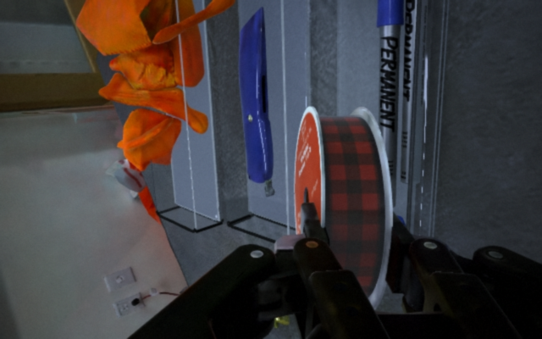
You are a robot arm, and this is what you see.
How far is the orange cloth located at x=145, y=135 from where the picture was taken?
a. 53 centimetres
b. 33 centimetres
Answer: b. 33 centimetres
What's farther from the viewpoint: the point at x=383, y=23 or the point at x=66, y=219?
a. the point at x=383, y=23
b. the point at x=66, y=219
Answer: b. the point at x=66, y=219
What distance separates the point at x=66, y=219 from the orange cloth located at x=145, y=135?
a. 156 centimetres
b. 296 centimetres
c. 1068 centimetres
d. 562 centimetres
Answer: a. 156 centimetres
